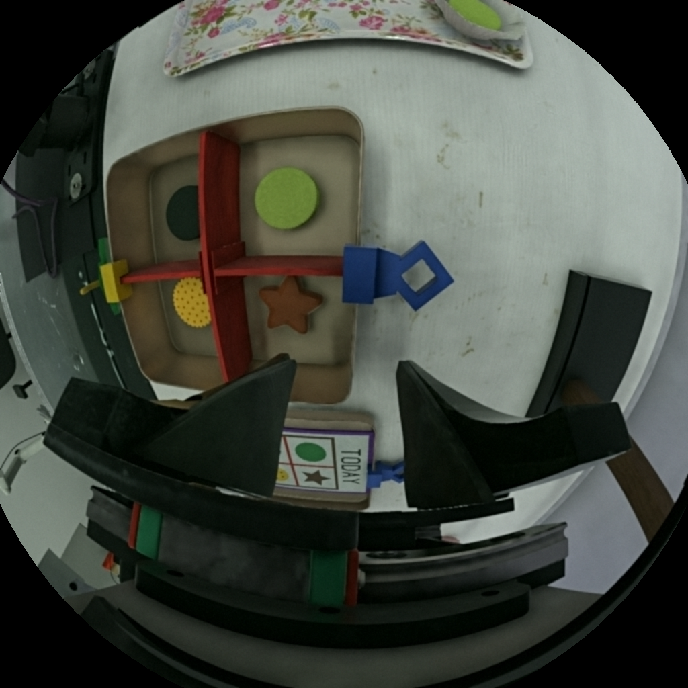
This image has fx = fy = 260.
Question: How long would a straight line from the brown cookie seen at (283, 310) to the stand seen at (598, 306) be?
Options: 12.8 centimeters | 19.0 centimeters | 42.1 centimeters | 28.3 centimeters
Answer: 28.3 centimeters

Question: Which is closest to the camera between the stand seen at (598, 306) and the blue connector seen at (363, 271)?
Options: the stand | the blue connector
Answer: the blue connector

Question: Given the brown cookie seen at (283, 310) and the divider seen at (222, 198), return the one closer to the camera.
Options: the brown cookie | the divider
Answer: the divider

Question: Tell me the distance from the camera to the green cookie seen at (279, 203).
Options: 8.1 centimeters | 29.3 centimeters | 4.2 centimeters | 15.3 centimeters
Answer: 15.3 centimeters

